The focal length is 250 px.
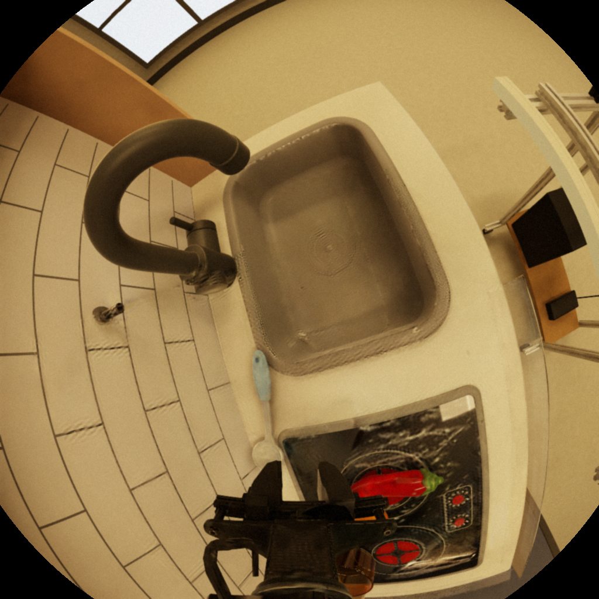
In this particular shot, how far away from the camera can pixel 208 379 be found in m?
0.222

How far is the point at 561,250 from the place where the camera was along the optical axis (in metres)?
0.377

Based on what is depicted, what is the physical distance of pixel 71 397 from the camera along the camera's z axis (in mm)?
99

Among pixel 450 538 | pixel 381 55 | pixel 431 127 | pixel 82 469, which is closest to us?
pixel 82 469

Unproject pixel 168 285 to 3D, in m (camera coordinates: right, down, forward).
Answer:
(-0.124, -0.013, 0.215)

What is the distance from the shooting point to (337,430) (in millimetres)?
201

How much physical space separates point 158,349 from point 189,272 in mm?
71

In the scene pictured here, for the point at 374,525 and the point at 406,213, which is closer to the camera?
the point at 374,525

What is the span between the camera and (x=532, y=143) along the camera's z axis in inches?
23.58

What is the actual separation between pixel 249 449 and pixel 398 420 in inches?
6.19

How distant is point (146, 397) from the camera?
0.504 ft

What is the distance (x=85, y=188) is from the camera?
141 mm

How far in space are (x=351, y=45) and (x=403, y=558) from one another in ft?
6.563

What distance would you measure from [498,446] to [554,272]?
0.817 m

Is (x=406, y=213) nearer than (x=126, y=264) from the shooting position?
No

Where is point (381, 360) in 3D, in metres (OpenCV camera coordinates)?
(0.068, 0.051, 0.197)

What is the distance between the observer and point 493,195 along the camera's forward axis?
2.275 ft
